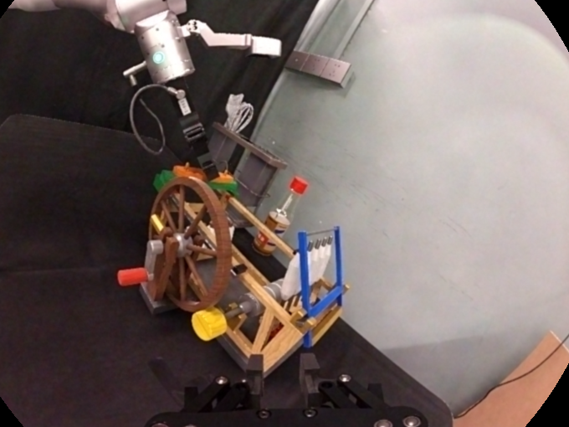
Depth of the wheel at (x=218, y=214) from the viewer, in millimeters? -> approx. 178mm
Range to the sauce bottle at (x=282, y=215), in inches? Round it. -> approx. 17in
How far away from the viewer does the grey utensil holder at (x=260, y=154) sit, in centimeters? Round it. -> approx. 45cm
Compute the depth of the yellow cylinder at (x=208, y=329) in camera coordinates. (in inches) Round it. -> approx. 7in
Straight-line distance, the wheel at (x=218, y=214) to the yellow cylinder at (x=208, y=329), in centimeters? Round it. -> approx. 10cm
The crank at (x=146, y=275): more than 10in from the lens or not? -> no
